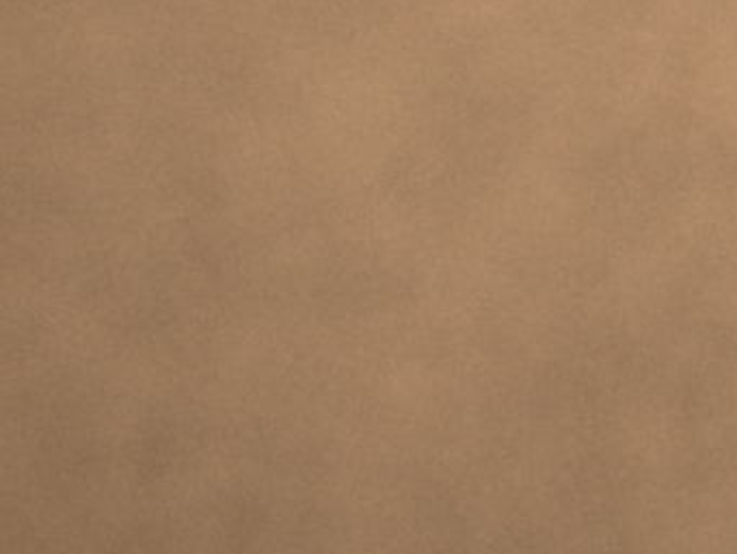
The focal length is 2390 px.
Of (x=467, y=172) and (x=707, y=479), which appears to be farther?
(x=707, y=479)

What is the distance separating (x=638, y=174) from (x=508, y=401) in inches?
3.74

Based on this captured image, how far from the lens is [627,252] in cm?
87.1

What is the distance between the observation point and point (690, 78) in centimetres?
86.1

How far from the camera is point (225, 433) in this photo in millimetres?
846

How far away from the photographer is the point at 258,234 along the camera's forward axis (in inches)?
32.75

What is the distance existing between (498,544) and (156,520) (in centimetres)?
12.9

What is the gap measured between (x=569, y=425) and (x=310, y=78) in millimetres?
165

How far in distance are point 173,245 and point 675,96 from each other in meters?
0.189

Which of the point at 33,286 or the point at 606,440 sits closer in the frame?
the point at 33,286

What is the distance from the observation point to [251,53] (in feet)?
2.677

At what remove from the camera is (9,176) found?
0.804 meters

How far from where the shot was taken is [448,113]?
84.0 centimetres

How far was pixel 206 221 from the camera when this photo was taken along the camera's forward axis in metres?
0.826

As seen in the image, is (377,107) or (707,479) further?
(707,479)

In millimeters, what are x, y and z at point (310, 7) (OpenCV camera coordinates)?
(-20, -92, 818)

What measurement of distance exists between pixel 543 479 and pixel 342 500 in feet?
0.252

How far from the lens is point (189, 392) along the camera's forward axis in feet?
2.751

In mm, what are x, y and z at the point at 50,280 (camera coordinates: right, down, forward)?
(-108, 1, 816)

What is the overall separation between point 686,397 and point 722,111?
0.108 metres

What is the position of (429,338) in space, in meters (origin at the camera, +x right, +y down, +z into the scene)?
(0.022, 0.022, 0.858)
